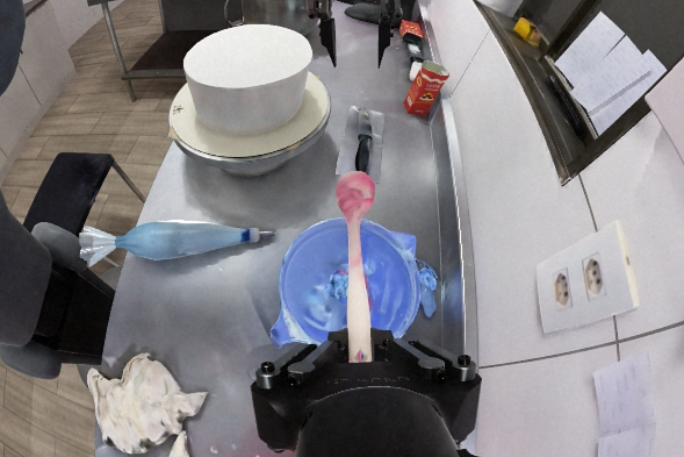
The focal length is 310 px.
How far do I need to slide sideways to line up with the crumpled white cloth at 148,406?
30.0 cm to the left.
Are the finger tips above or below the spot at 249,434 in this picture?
Above.
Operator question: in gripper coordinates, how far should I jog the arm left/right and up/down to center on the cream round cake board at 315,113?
6.3 cm to the left and 28.6 cm up.
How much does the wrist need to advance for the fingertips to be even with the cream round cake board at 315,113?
27.4 cm.
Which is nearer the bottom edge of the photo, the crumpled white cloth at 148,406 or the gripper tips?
The crumpled white cloth at 148,406.
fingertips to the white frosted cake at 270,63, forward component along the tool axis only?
17.1 cm.
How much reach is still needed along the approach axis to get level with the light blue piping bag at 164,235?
19.7 cm.
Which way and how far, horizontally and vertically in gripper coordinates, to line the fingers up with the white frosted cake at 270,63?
12.2 cm to the left and 32.9 cm up.
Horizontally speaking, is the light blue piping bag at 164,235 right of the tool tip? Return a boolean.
False
